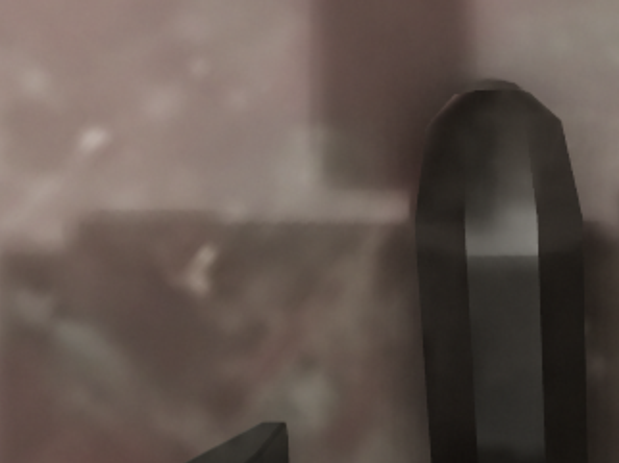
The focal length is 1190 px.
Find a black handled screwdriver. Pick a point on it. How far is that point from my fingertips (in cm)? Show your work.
Where the fingertips would meet: at (499, 462), depth ≈ 12.7 cm
Black handled screwdriver: at (493, 458), depth ≈ 13.5 cm
Forward = object depth − fingertip depth = 13.5 − 12.7 = 0.8 cm
Right of the fingertips ≈ 0.0 cm
Down from the fingertips ≈ 0.2 cm
Total distance = √(forward² + right² + down²) = √(0.8² + 0.0² + 0.2²) = 0.8 cm
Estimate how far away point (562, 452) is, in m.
0.137
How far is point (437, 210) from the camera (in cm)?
14.2
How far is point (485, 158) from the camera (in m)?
0.140
